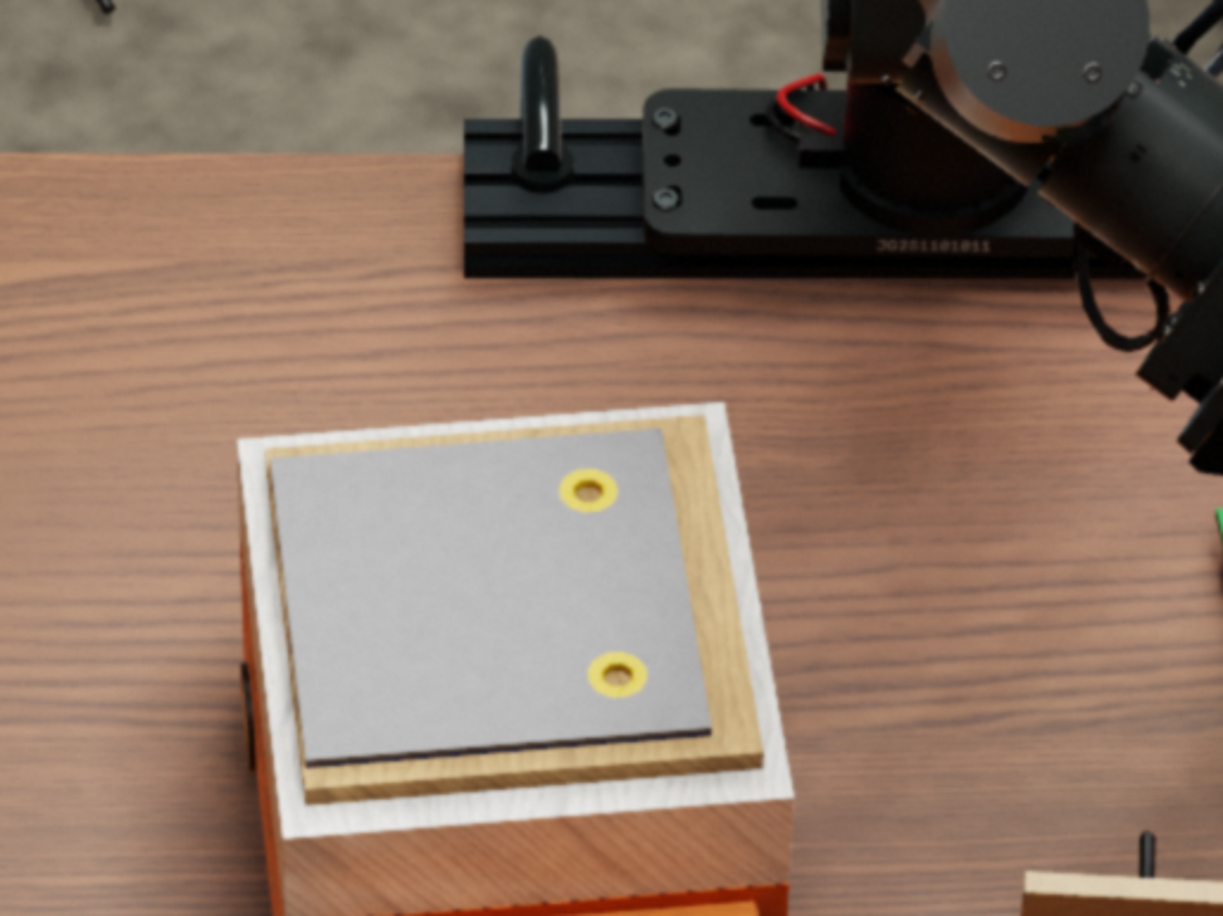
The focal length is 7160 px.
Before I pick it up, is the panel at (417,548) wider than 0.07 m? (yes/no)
yes

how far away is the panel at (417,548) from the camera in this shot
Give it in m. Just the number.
2.23

